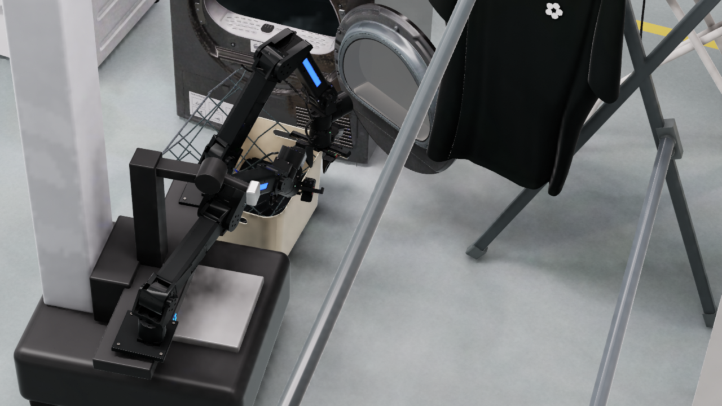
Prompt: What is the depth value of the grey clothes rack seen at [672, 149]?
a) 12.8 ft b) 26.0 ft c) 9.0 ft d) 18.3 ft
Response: a

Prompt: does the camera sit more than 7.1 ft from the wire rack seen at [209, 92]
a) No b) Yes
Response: b

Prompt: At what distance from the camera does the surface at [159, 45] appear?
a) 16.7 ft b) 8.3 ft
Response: a

